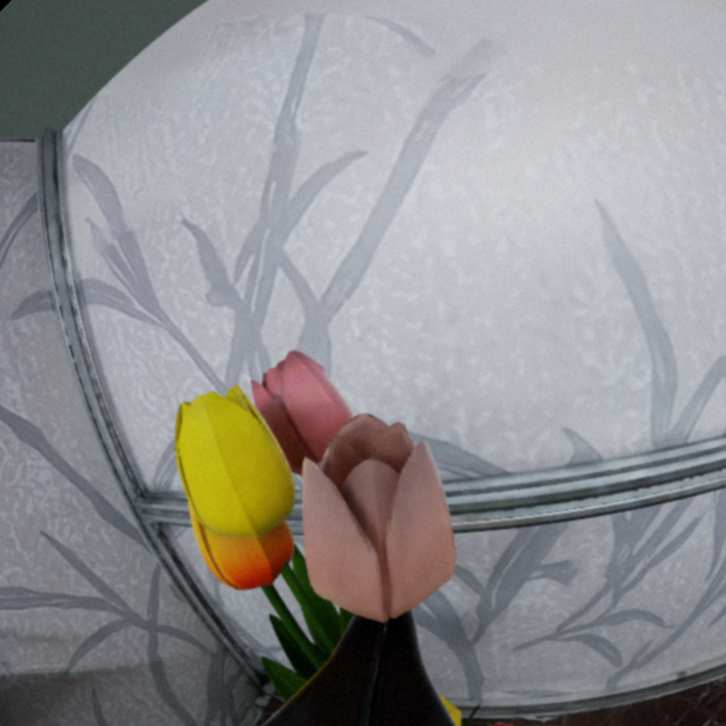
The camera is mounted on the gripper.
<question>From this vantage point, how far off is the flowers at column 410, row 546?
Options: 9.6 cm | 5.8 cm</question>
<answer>5.8 cm</answer>
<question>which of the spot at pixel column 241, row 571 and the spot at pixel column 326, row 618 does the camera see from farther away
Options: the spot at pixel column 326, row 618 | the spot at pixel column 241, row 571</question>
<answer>the spot at pixel column 326, row 618</answer>
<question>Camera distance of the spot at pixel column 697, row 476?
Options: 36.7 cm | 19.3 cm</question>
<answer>19.3 cm</answer>
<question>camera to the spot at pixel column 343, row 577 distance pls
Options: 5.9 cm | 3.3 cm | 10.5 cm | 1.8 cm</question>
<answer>5.9 cm</answer>
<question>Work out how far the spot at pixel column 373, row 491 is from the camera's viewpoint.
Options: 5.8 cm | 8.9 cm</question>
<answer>5.8 cm</answer>
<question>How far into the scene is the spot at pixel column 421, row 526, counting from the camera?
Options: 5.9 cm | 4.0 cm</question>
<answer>5.9 cm</answer>
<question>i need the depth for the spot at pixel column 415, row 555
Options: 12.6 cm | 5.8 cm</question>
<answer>5.8 cm</answer>
